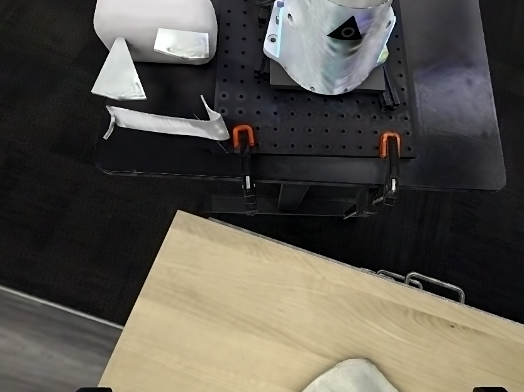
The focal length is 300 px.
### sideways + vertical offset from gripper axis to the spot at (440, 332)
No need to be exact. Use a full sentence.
The alignment correction needed for the spot at (440, 332) in gripper coordinates is 18 centimetres right and 14 centimetres down.

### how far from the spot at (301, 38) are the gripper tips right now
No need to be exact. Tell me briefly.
Distance from the fingertips to the spot at (301, 38): 37 centimetres.

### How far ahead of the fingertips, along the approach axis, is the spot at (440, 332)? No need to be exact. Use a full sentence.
In the pointing direction, the distance still to close between the jaws and the spot at (440, 332) is 30 centimetres.

